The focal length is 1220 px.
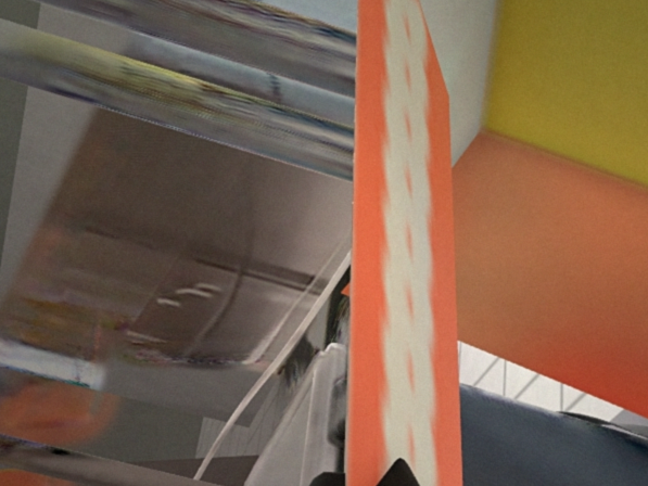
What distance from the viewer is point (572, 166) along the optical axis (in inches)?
9.33

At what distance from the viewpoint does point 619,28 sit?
20.9cm

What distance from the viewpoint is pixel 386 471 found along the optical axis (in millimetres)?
104

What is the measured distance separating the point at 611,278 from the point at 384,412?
0.127 metres

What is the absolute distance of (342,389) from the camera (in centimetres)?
77.5

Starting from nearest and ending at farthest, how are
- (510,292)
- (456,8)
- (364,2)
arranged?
(364,2) → (456,8) → (510,292)

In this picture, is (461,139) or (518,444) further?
(518,444)

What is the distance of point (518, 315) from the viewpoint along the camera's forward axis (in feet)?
0.726

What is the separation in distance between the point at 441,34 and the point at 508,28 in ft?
0.080

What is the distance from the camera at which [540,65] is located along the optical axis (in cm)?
22.3

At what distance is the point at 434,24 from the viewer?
19.6 centimetres

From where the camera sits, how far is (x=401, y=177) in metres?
0.128

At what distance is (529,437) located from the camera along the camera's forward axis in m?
0.821

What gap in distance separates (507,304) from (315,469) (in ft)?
1.809

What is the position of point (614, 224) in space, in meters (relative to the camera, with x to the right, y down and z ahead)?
(0.055, -0.004, 0.230)

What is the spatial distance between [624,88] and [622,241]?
0.096 feet

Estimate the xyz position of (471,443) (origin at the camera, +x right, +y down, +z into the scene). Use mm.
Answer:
(97, 132, 802)

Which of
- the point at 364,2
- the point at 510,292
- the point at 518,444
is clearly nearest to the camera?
the point at 364,2

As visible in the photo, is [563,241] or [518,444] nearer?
[563,241]

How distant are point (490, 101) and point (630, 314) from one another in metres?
0.049

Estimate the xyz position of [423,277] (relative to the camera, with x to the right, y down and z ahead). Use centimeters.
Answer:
(1.1, 0.4, 12.8)

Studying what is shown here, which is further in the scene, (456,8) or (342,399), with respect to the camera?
(342,399)
